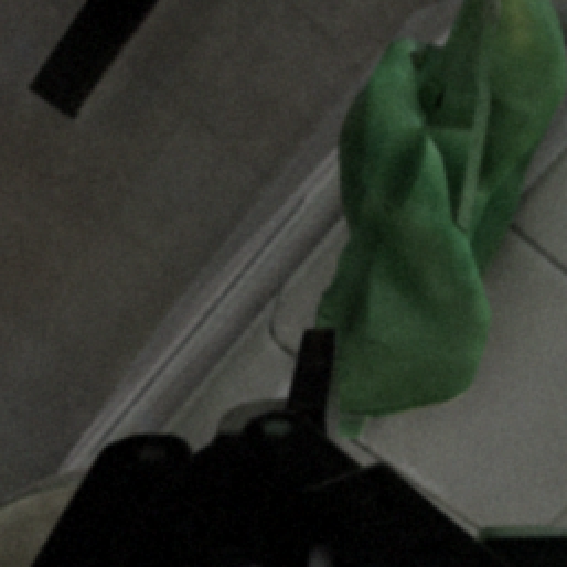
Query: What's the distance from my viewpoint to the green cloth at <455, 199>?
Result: The camera is 9.0 in from the green cloth at <455, 199>.
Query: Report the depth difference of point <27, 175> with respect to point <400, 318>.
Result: It's 40.1 in farther away.
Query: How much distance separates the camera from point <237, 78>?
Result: Roughly 45.8 in.
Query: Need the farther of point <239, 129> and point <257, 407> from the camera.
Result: That's point <239, 129>.
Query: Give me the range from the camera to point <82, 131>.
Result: Roughly 47.9 in.
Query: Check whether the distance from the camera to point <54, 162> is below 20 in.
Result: No.
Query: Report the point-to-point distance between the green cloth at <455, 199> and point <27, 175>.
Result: It comes to 44.4 in.
